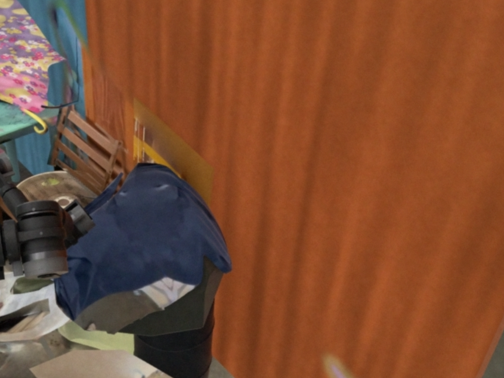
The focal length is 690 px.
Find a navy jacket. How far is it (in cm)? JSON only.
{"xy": [135, 267], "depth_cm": 197.4}
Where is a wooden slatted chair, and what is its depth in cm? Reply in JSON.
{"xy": [99, 158], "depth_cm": 271.8}
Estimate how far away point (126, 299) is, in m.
1.937
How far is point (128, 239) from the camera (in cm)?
200.2
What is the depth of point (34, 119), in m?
2.863
